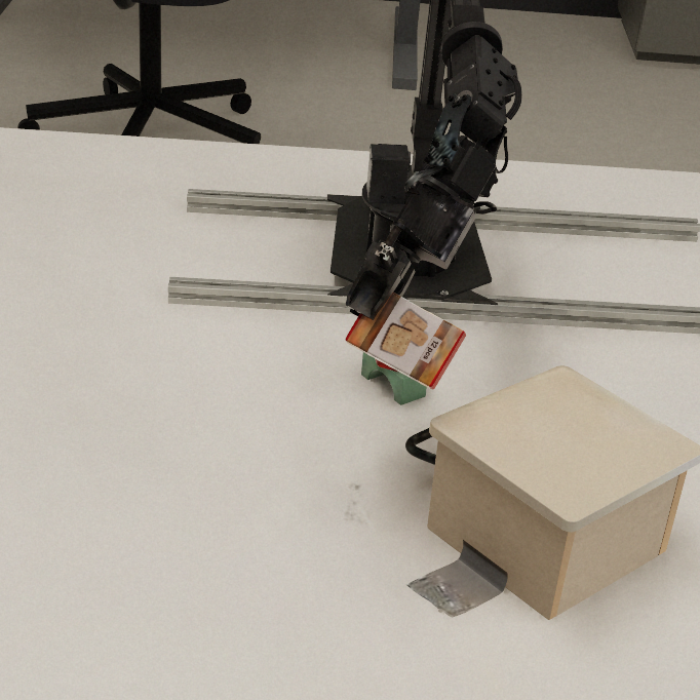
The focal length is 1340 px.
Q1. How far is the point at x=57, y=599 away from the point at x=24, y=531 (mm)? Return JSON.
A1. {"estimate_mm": 86}

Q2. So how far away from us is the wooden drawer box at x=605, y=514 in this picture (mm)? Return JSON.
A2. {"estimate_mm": 946}

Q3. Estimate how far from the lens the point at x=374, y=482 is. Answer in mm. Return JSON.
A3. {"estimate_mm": 1116}

